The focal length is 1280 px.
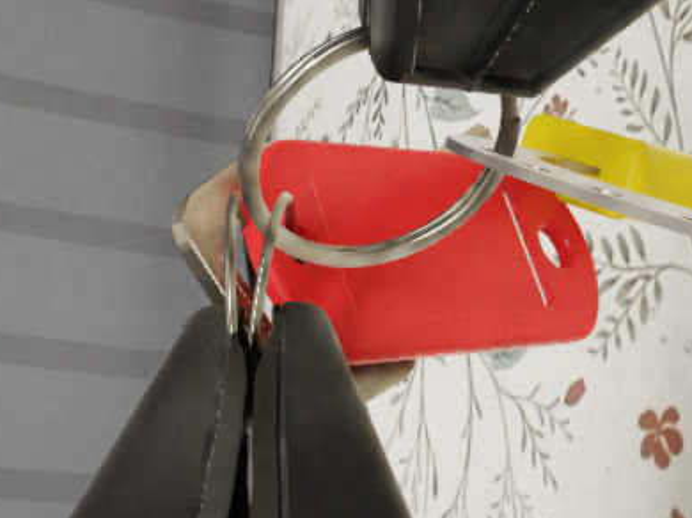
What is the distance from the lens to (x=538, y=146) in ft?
0.47

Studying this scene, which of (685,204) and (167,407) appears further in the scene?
(685,204)

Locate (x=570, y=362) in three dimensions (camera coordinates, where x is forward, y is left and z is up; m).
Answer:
(0.366, -0.064, -0.030)

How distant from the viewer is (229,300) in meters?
0.09

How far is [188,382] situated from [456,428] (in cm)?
33.2

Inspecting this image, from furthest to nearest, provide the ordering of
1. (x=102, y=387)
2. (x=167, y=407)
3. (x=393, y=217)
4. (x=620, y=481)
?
(x=102, y=387)
(x=620, y=481)
(x=393, y=217)
(x=167, y=407)

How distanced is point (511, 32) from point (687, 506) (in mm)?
251

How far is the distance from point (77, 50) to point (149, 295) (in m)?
0.12

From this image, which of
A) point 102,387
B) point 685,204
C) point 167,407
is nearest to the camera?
point 167,407

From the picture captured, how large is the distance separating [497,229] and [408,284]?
0.02m

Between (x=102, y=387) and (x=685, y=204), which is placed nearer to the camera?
(x=685, y=204)

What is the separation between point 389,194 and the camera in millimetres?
122

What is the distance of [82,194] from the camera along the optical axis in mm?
569

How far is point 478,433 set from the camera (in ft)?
1.31

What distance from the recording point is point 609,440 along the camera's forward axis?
1.137 feet

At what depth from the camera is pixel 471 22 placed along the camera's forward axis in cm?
9.0

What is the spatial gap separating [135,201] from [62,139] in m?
0.04

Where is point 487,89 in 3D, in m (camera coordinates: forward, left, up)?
(0.095, -0.010, 0.012)

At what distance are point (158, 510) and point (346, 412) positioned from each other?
15mm

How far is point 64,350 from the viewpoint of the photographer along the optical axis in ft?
1.81

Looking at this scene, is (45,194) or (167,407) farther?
(45,194)

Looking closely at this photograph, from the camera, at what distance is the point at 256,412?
0.265 ft

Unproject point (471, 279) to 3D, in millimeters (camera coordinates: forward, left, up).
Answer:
(125, -12, -2)
